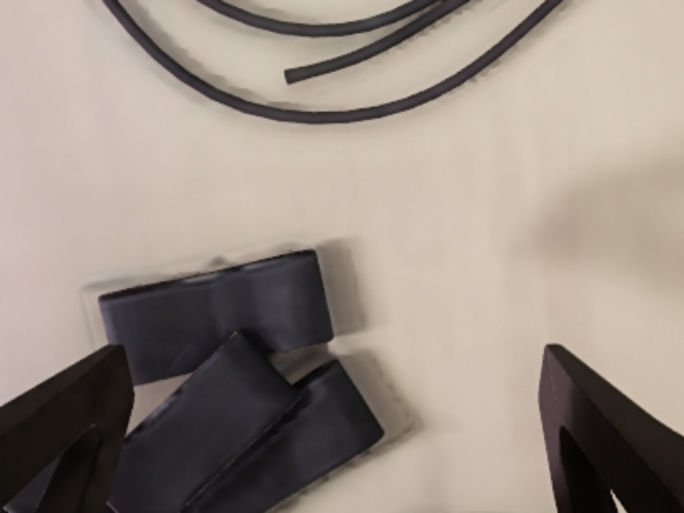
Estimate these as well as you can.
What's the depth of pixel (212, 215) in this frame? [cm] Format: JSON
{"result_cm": 17.7}
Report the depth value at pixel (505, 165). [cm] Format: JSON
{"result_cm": 17.0}
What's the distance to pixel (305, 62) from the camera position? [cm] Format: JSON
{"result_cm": 16.8}
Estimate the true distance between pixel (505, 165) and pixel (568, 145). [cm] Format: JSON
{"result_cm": 1.7}
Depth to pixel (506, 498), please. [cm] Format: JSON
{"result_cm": 18.7}
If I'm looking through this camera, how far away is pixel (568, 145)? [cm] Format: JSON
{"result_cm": 16.8}
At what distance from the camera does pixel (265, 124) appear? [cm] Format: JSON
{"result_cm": 17.2}
